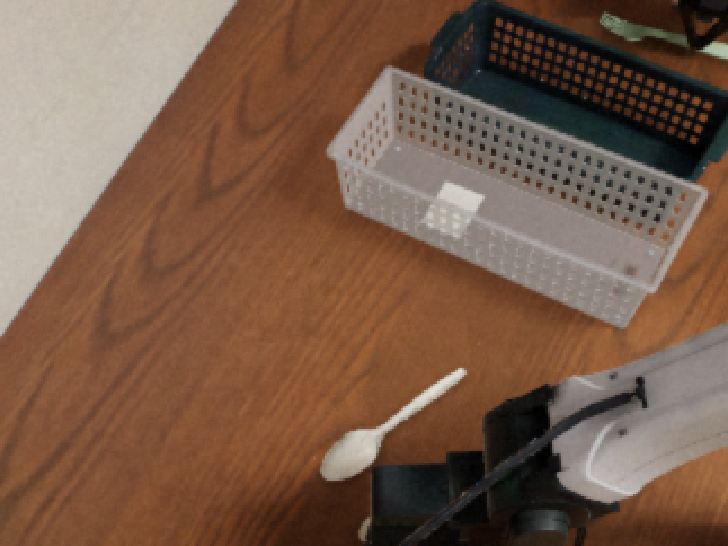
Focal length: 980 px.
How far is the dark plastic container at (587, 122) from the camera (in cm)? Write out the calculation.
True size ≈ 10.0 cm
Opposite edges: (565, 133), (601, 41)
Apparent size = √((601 - 565)² + (133 - 41)²) = 99 px
Distance from the camera = focal length × true size / apparent size = 980 × 10.0 / 99 = 99.0 cm
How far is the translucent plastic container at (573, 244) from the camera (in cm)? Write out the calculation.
True size ≈ 34.8 cm
Opposite edges: (342, 124), (671, 261)
Apparent size = √((671 - 342)² + (261 - 124)²) = 356 px
Distance from the camera = focal length × true size / apparent size = 980 × 34.8 / 356 = 95.8 cm
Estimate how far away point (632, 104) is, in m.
1.064
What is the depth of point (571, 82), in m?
1.038
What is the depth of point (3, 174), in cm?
89.3
